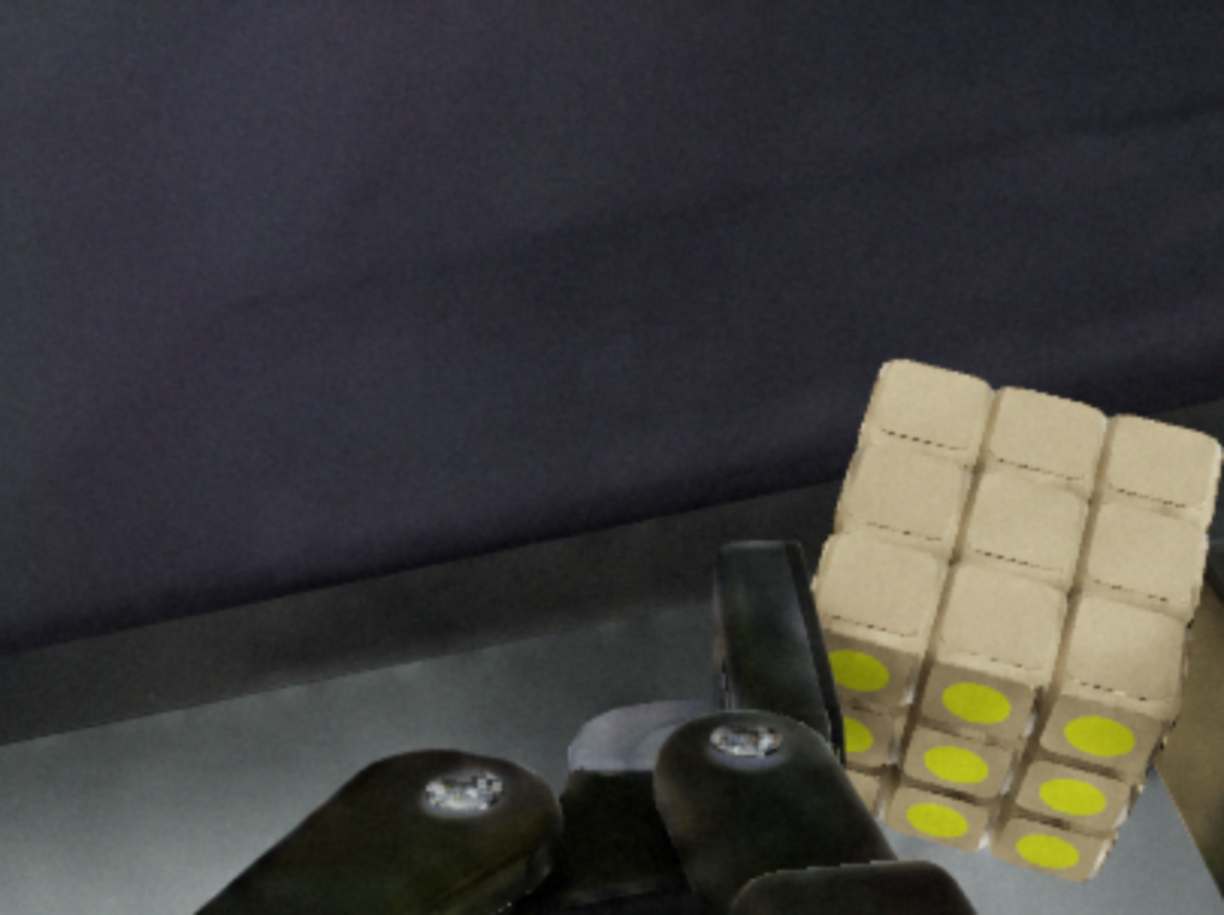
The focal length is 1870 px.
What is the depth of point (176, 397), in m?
0.34
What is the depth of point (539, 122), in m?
0.36
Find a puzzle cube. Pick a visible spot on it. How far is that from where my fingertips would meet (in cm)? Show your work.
Where the fingertips would meet: at (974, 638), depth ≈ 16.9 cm
Puzzle cube: at (1035, 744), depth ≈ 15.6 cm
Ahead = object depth - fingertip depth = 15.6 - 16.9 = -1.3 cm
Right of the fingertips ≈ 0.3 cm
Down from the fingertips ≈ 0.9 cm
Straight-line distance = sqrt(ahead^2 + right^2 + down^2) = sqrt((-1.3)^2 + 0.3^2 + 0.9^2) = 1.6 cm
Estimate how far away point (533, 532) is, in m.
0.31
